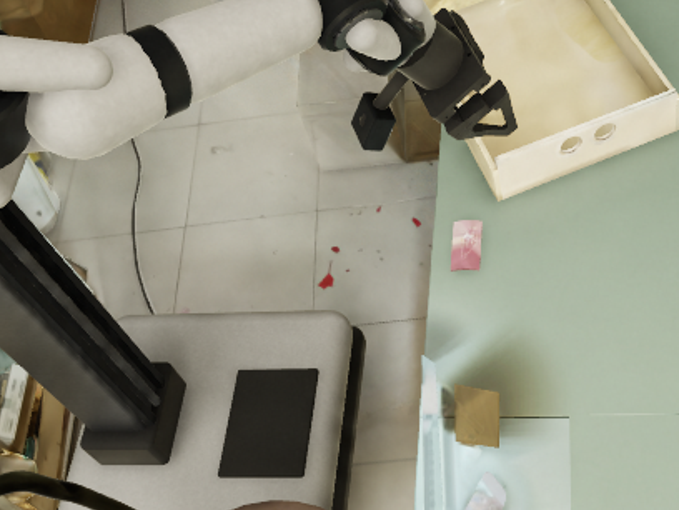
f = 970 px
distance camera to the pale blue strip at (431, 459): 93.5 cm.
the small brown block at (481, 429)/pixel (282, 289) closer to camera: The small brown block at (481, 429).
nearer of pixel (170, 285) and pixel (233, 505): Pixel (233, 505).
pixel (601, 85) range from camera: 113.2 cm.
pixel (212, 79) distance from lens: 69.6 cm.
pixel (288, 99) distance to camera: 240.2 cm.
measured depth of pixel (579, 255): 102.1 cm.
